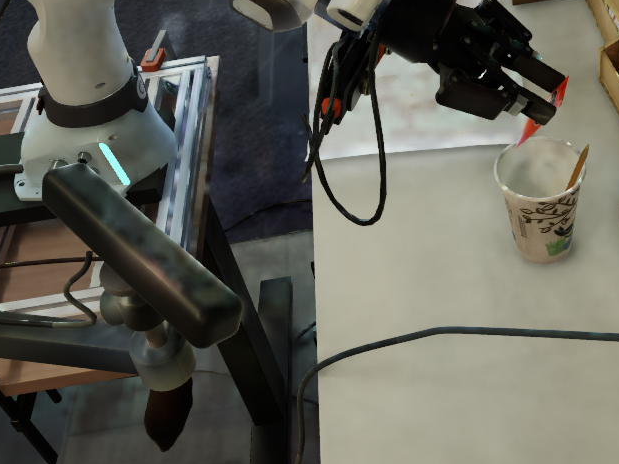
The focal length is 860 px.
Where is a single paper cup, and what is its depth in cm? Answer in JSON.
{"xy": [550, 158], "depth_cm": 88.8}
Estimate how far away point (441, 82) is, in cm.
73.8
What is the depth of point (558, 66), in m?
1.145
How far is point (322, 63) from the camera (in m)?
1.215
